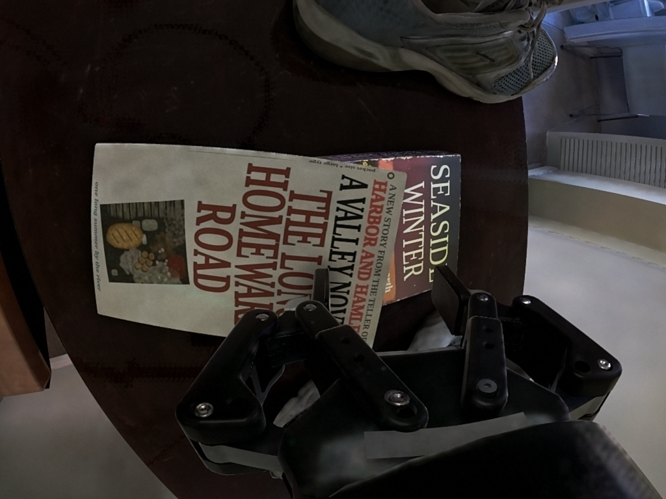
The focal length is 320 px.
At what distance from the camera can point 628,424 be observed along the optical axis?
1.047ft

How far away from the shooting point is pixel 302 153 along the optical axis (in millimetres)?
209

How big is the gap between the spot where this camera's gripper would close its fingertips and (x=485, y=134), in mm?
208

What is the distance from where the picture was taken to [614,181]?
109.4 cm

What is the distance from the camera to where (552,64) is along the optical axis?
0.220 meters

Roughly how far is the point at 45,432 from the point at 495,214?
106.9cm

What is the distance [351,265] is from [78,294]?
0.616 ft

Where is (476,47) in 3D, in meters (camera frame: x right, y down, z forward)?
(0.096, -0.135, 0.165)

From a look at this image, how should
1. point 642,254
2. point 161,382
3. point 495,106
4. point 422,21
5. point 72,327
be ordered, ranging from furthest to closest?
point 642,254, point 495,106, point 161,382, point 72,327, point 422,21

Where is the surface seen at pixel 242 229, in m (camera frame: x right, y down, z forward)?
(-0.047, -0.011, 0.159)

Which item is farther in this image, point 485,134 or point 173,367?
point 485,134

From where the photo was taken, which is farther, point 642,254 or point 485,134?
point 642,254

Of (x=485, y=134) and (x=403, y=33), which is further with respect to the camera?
(x=485, y=134)

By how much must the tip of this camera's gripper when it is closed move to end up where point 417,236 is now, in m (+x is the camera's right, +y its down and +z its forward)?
(0.037, -0.029, 0.057)

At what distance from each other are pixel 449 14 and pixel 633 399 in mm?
701

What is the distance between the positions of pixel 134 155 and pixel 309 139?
11.6 centimetres

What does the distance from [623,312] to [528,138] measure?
1.199 meters

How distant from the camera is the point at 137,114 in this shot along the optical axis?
159 millimetres

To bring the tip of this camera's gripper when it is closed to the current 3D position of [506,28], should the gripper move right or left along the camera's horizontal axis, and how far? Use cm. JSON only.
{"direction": "right", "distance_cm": 7.7}

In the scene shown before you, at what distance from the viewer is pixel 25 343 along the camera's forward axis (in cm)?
17.0

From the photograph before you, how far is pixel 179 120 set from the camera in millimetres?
171

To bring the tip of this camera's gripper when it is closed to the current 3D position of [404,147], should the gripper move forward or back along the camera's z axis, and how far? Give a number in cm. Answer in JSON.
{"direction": "forward", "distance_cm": 6.8}

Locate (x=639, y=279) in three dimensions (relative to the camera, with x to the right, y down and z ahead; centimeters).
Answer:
(99.4, 9.8, 67.6)

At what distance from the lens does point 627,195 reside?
87.3cm

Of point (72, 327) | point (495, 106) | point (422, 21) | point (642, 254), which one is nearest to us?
point (422, 21)

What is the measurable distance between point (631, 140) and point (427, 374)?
1.848 meters

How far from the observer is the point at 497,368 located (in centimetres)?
7.6
